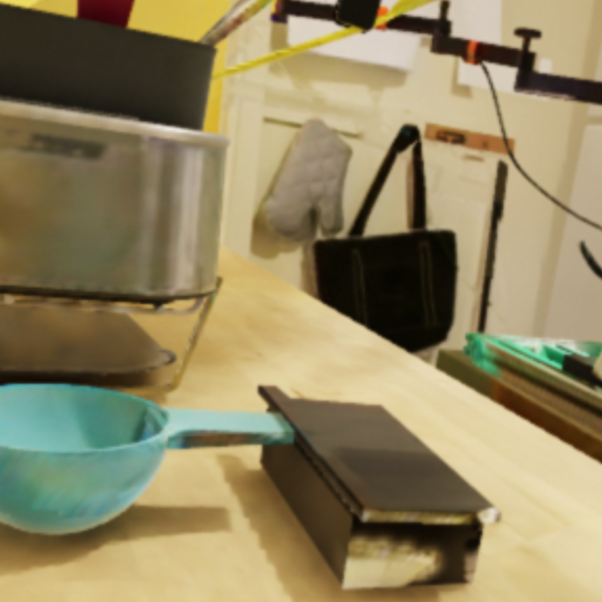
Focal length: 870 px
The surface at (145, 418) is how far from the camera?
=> 28.9 cm
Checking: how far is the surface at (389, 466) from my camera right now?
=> 26.8 cm
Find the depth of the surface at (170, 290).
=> 37.1 cm
